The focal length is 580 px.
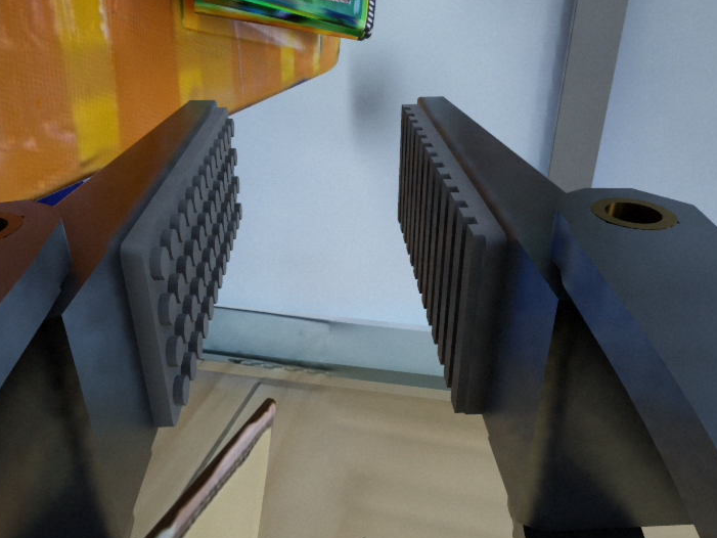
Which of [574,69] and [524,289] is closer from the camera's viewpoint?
[524,289]

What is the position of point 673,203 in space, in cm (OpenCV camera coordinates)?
(2.5, -0.5, 4.6)

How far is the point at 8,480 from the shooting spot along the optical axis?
4.6 centimetres

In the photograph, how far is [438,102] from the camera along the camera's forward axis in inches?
3.75

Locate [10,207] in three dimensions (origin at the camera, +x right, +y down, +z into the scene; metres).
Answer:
(-0.027, -0.005, 0.045)

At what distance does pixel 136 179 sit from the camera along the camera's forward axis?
0.208 ft

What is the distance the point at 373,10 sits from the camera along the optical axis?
36.2cm

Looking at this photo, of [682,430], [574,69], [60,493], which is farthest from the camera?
[574,69]

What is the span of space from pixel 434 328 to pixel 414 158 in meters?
0.027

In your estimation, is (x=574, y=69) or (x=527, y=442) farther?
(x=574, y=69)

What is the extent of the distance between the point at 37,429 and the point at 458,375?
3.9 centimetres

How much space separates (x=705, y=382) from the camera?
0.088ft

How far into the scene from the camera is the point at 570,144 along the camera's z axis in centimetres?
83.9

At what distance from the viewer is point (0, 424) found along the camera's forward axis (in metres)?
0.043

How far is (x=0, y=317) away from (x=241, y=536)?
0.237m

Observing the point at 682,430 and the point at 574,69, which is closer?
the point at 682,430

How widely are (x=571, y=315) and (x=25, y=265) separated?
0.037 meters

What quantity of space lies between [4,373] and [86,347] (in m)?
0.011

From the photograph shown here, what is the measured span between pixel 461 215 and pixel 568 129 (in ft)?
2.787

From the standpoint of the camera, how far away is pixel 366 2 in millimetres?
349

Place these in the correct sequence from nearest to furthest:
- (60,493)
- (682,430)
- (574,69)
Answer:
(682,430) < (60,493) < (574,69)

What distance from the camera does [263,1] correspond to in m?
0.248

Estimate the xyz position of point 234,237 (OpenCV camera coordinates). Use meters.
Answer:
(-0.021, -0.005, 0.097)
